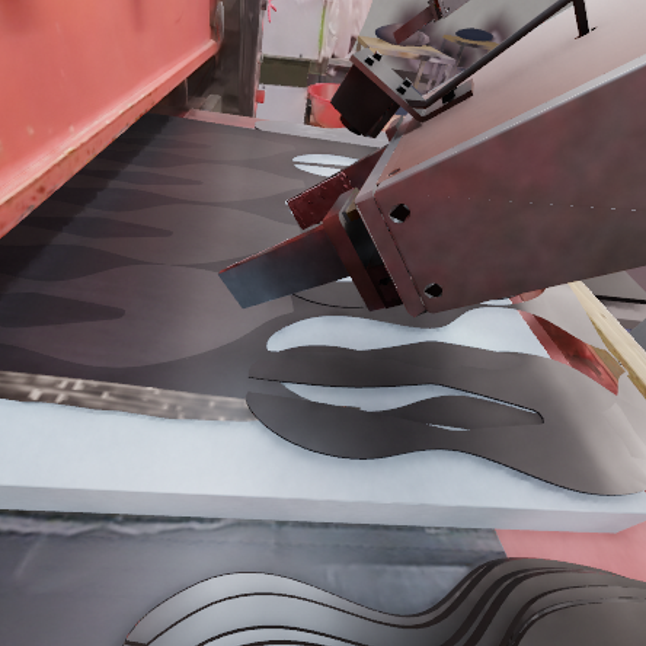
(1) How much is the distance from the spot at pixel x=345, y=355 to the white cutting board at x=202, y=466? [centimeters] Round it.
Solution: Around 13 centimeters, point to point.
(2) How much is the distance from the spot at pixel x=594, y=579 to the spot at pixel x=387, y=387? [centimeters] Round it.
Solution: Around 15 centimeters, point to point.
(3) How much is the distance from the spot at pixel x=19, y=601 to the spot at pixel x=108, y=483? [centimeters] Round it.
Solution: Around 7 centimeters, point to point.
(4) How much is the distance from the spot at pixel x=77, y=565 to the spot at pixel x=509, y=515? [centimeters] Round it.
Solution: Around 25 centimeters, point to point.
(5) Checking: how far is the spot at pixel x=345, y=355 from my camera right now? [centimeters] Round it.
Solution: 28 centimeters or so.
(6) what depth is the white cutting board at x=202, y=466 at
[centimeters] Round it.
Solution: Somewhere near 19 centimeters.
